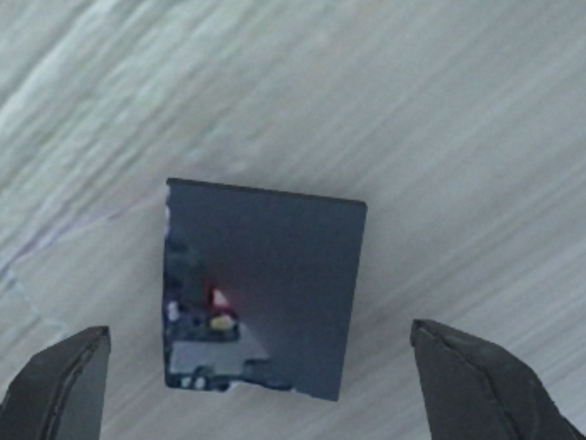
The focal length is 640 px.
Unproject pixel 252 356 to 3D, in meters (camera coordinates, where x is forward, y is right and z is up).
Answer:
(0.153, -0.010, -0.033)

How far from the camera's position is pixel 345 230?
0.139 m

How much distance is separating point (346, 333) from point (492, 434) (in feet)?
0.218

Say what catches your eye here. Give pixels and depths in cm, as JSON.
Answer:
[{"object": "dark phone cover", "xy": [287, 308], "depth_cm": 14.7}]

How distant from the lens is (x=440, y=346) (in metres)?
0.108

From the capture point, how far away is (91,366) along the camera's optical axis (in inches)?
3.95

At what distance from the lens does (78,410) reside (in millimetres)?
91

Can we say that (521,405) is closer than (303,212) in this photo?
Yes

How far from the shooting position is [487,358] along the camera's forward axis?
9.8cm

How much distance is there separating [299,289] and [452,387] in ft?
0.164

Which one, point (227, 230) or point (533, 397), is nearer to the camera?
point (533, 397)

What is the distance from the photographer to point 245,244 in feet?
0.454

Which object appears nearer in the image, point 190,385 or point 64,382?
point 64,382

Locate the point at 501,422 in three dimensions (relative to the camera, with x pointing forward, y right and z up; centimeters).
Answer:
(8.5, 2.7, -2.7)

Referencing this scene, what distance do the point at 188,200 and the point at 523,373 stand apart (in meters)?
0.072

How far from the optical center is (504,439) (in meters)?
0.084

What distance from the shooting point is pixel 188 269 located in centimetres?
14.0

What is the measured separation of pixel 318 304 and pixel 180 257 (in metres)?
0.034
